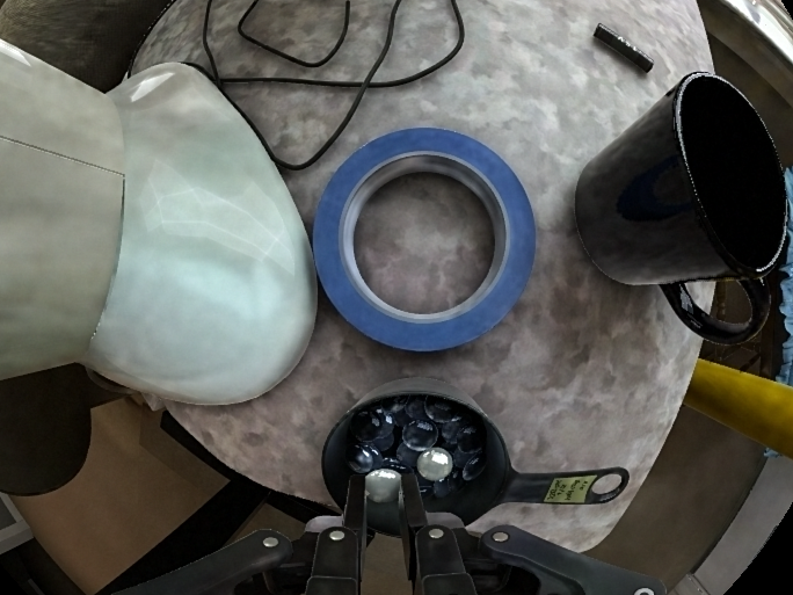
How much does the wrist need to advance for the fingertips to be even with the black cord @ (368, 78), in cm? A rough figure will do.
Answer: 4 cm
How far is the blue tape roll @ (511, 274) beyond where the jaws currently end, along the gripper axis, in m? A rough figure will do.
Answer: 0.02 m
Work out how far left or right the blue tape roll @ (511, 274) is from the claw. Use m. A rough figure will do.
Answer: 0.06 m right
